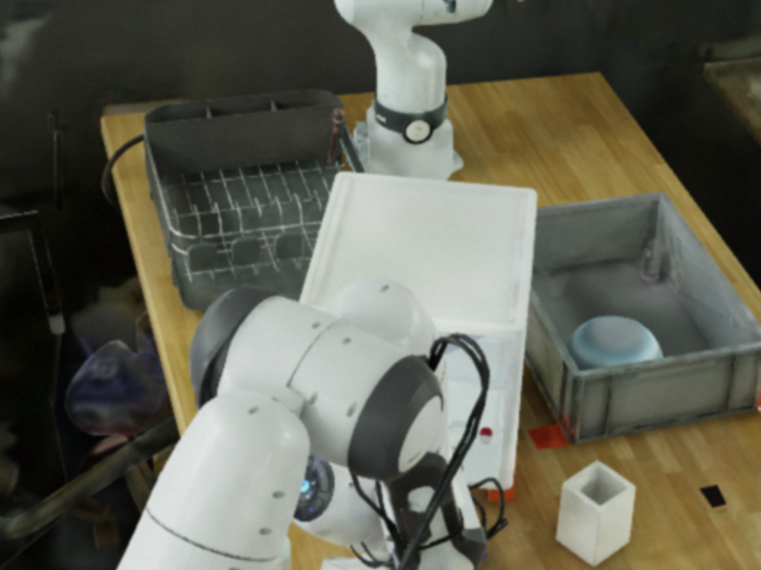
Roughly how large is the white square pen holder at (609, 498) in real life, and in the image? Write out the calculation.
Real size ≈ 12.5 cm
Edge pixels: (589, 563), (601, 463)
Size in the image = √((601 - 589)² + (563 - 463)²) = 101 px
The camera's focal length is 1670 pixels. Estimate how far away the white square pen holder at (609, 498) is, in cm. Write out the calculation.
Distance = focal length × real size / size in the image = 1670 × 12.5 / 101 = 206.7 cm
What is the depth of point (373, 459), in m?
1.33
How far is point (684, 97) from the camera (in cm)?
340.8
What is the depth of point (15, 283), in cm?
304.5
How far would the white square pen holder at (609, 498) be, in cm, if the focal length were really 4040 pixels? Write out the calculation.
Distance = focal length × real size / size in the image = 4040 × 12.5 / 101 = 500.0 cm
